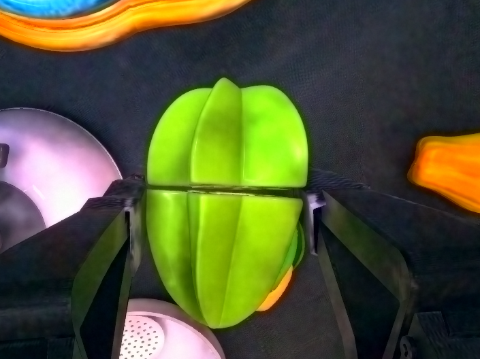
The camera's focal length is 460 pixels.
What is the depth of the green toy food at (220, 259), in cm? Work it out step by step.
Actual size ~ 4.2 cm
Edges: (152, 256), (283, 263)
Size in the image = sqrt((283 - 152)**2 + (263 - 256)**2) = 131 px
Distance = focal length * actual size / size in the image = 460 * 4.2 / 131 = 14.7 cm
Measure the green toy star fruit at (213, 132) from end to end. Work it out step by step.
Actual size ~ 4.7 cm
Edges: (154, 131), (306, 136)
Size in the image = sqrt((306 - 154)**2 + (136 - 131)**2) = 152 px
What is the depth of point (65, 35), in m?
0.166
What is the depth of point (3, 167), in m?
0.242
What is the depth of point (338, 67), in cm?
28.7
